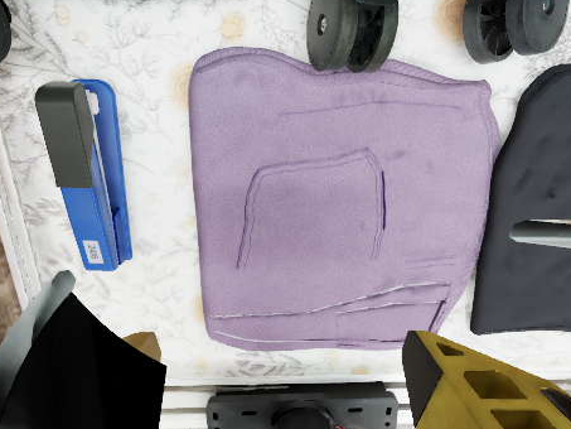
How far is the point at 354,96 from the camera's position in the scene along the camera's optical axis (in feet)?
0.985

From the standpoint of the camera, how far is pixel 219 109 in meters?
0.301

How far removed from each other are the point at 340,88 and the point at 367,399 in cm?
29.6

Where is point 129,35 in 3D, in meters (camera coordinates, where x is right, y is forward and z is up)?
(-0.121, 0.295, 0.137)

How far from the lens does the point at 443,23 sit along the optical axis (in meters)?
0.297

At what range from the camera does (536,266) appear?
33.0 centimetres

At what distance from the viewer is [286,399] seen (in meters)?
0.359

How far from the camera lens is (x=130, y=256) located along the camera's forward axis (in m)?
0.331

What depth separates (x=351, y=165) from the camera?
31.4cm

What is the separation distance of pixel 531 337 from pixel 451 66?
0.929ft

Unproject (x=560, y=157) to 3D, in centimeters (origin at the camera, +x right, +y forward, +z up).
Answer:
(22.6, 30.6, 4.6)

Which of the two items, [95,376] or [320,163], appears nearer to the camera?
[95,376]

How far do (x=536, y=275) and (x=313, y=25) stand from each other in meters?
0.292

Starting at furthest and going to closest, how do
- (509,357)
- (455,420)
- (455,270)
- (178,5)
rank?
1. (509,357)
2. (455,270)
3. (178,5)
4. (455,420)

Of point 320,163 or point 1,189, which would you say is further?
point 1,189

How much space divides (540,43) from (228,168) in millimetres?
236

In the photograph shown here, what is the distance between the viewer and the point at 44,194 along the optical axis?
0.324 meters
